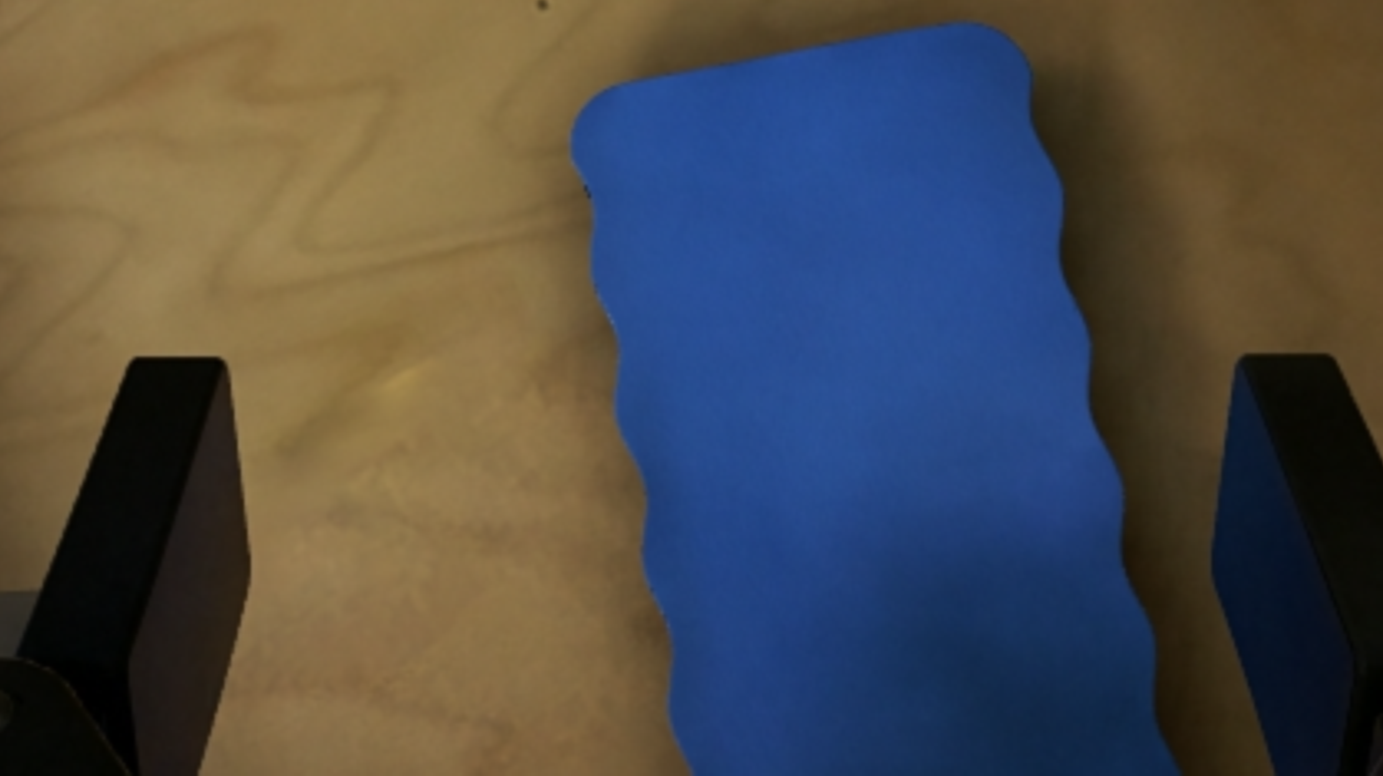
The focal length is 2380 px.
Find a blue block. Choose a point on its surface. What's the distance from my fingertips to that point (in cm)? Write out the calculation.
Where the fingertips would meet: pixel (731, 396), depth ~ 19.1 cm
Blue block: pixel (972, 599), depth ~ 25.4 cm
Forward = object depth - fingertip depth = 25.4 - 19.1 = 6.3 cm
Right of the fingertips ~ 2.7 cm
Down from the fingertips ~ 2.7 cm
Total distance = sqrt(forward**2 + right**2 + down**2) = sqrt(6.3**2 + 2.7**2 + 2.7**2) = 7.4 cm
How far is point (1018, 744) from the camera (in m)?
0.25
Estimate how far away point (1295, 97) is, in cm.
28.4
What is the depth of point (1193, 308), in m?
0.28
